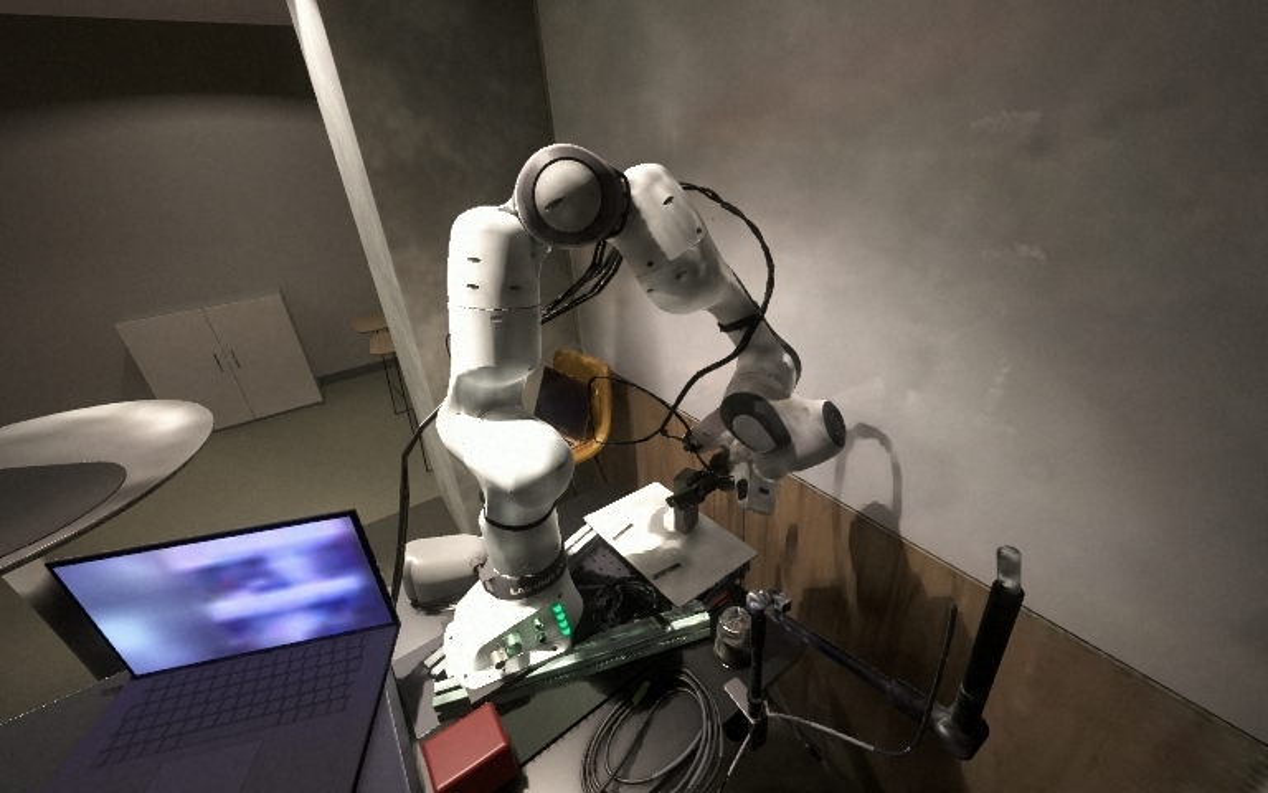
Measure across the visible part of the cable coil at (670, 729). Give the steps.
Physical size ~ 18.1 cm
Opposite edges: (594, 729), (722, 729)
Size in the image = 722 - 594 = 128 px
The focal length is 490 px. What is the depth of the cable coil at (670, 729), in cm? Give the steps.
Distance = focal length * physical size / size in the image = 490 * 18.1 / 128 = 69.3 cm
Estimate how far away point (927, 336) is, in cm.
82.7
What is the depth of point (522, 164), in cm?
166.6
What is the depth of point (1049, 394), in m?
0.71
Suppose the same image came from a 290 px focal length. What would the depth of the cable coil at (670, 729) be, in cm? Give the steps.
Distance = focal length * physical size / size in the image = 290 * 18.1 / 128 = 41.0 cm
